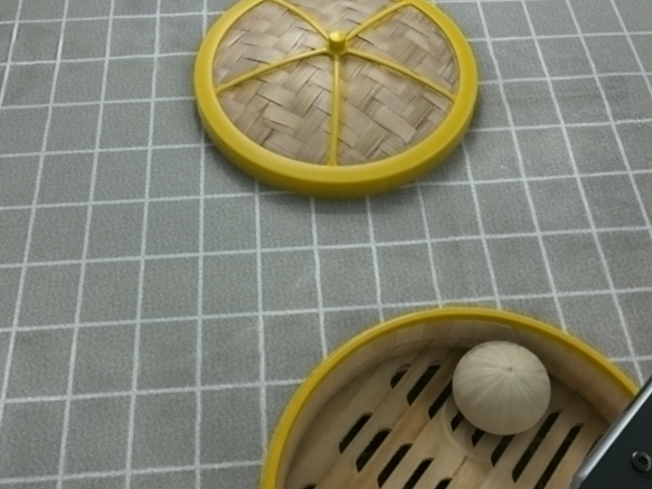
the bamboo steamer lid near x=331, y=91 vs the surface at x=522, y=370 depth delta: 14 centimeters
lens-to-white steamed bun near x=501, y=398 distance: 41 centimeters
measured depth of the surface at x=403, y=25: 60 centimeters
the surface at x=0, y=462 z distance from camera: 45 centimeters
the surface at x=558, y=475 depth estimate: 42 centimeters
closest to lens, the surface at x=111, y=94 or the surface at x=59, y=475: the surface at x=59, y=475
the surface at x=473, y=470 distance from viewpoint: 42 centimeters
